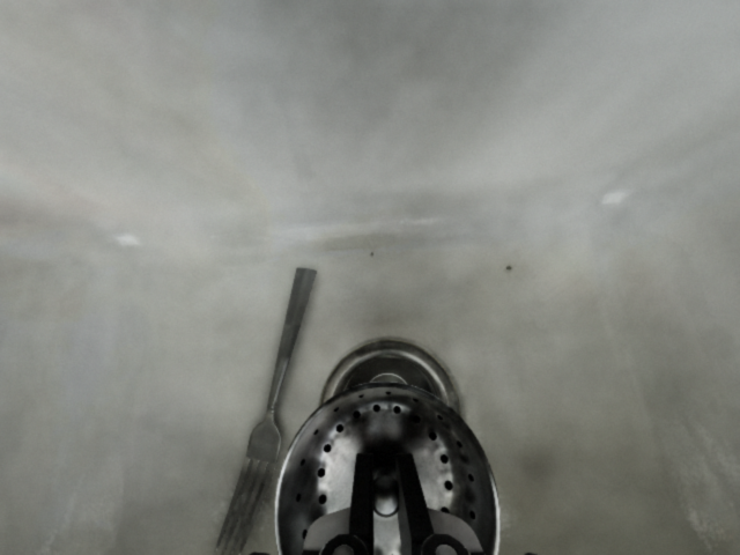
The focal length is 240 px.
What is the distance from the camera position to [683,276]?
0.609ft

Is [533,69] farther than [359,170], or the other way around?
[359,170]

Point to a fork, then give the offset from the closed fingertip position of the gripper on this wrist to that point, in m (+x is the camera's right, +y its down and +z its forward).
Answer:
[264,443], offset (-0.089, 0.047, 0.090)

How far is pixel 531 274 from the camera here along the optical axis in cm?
21.9

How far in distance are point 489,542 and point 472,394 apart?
12.1 centimetres

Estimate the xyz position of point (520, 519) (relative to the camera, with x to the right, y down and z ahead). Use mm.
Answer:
(109, 175, 174)

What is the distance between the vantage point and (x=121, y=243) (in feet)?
0.710

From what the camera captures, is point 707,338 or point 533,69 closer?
point 533,69

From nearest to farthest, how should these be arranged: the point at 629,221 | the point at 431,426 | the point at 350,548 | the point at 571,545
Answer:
the point at 350,548, the point at 431,426, the point at 571,545, the point at 629,221

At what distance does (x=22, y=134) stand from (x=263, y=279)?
153mm

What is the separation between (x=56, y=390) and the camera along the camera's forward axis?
17.8cm

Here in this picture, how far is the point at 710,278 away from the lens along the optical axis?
17.5 centimetres

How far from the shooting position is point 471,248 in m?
0.226

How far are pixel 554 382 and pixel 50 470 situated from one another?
1.242ft

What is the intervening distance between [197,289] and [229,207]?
8.3 centimetres

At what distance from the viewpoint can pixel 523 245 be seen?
225 millimetres

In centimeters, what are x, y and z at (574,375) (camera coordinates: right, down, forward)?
(16.7, 8.0, 19.7)

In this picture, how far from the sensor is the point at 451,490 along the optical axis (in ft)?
0.331
